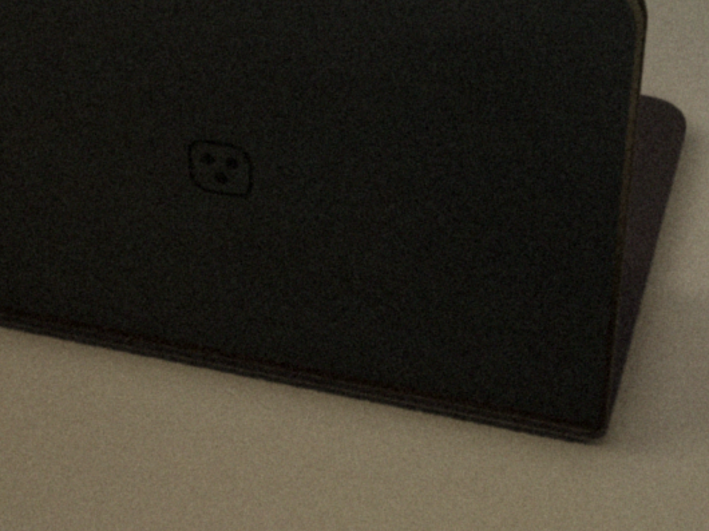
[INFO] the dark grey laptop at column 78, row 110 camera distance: 797 mm
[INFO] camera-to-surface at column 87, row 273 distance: 862 mm
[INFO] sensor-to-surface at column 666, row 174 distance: 960 mm
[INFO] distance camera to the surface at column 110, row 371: 892 mm
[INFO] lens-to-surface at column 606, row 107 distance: 715 mm
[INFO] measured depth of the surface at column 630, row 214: 938 mm
